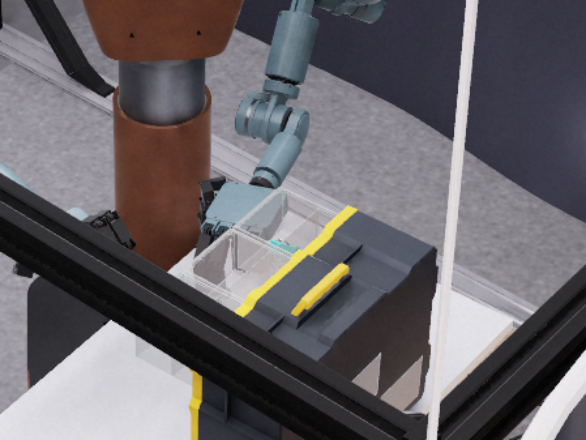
(1) Please tell me the depth of the spot at pixel (76,379) as seen from the camera. I need it in cm. Answer in JSON.
Solution: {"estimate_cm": 380}
(2) In this picture, how far from the camera is the spot at pixel (55,175) in cm? Answer in JSON.
Solution: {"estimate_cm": 518}
(3) Find the depth of the spot at pixel (26,195). I need it in cm. Answer in JSON.
Solution: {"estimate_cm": 201}
